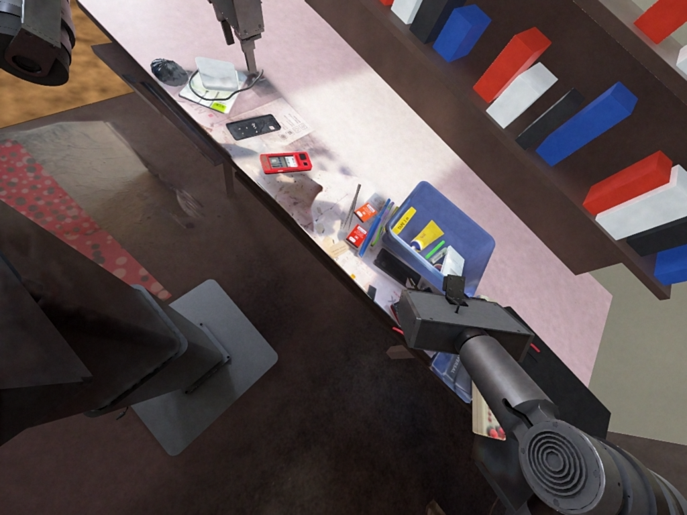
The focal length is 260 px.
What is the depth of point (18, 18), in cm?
30.9
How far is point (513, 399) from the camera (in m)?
0.219
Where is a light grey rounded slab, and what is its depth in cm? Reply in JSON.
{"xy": [216, 76], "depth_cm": 61.6}
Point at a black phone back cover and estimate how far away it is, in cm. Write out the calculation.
Position in the image: (262, 121)
Endpoints: (230, 132), (277, 121)
Apparent size = √((277 − 230)² + (132 − 121)²) = 48 px
Physical size ≈ 12.0 cm
Distance from the camera = focal length × physical size / apparent size = 260 × 12.0 / 48 = 65.0 cm
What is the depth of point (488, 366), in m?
0.257
